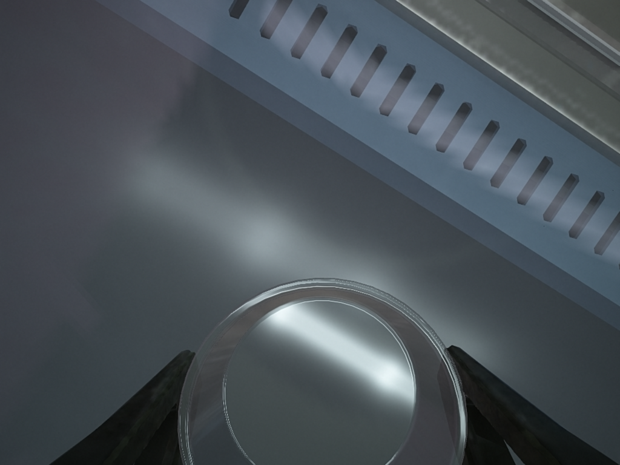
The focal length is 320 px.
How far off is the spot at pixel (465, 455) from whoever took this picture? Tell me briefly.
Approximately 84 millimeters.
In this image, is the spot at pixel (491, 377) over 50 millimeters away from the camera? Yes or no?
Yes
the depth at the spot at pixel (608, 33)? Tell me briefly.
The spot at pixel (608, 33) sits about 100 millimeters away.
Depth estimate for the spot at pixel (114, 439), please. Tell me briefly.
Looks like 60 millimeters.
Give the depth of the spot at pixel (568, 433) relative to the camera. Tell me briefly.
I'd say 61 millimeters.
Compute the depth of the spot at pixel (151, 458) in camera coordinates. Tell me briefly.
Approximately 81 millimeters.
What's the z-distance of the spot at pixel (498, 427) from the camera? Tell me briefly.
Somewhere near 70 millimeters.
